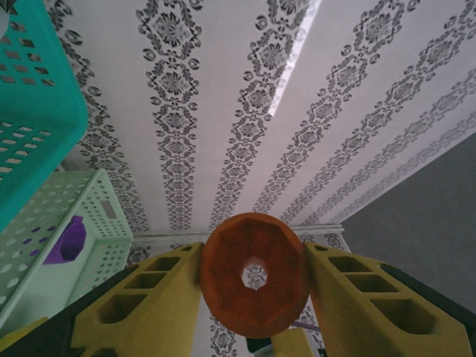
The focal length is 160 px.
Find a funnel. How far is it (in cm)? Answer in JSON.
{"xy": [265, 313], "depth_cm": 7.8}
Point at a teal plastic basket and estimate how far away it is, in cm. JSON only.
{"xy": [43, 110], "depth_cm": 17.6}
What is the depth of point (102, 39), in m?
0.192
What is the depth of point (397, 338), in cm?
3.5
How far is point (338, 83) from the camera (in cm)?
27.4
